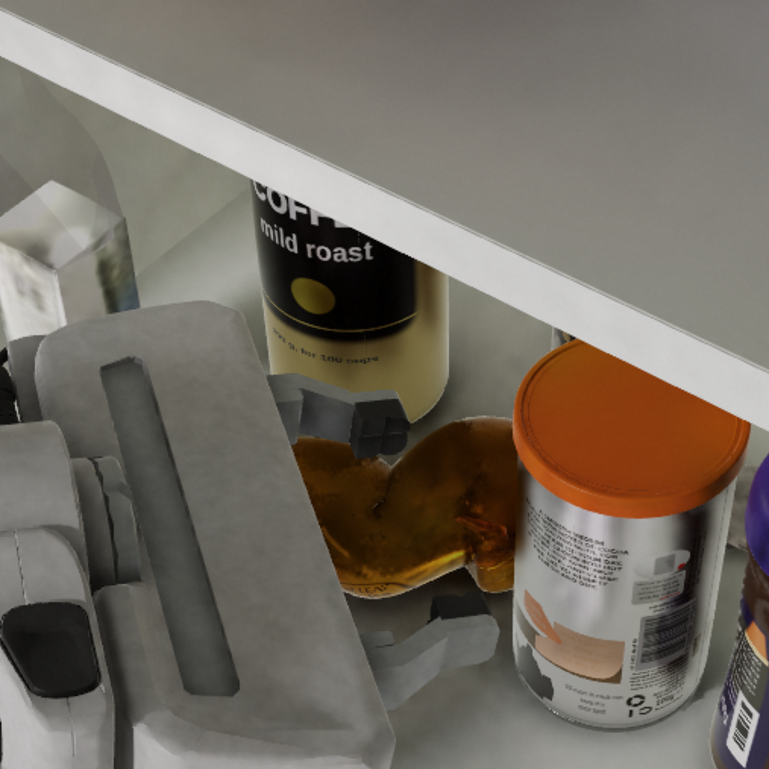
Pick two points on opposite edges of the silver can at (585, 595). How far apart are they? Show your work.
Physical size ≈ 7.0 cm
Edge pixels: (514, 589), (715, 608)
Size in pixels = √((715 − 514)² + (608 − 589)²) = 202 px
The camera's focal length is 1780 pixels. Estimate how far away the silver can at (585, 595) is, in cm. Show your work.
Depth = focal length × physical size / size in pixels = 1780 × 7.0 / 202 = 61.7 cm
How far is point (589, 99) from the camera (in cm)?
47.5
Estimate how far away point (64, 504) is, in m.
0.50
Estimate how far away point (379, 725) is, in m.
0.49
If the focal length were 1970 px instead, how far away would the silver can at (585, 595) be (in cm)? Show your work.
Depth = focal length × physical size / size in pixels = 1970 × 7.0 / 202 = 68.3 cm
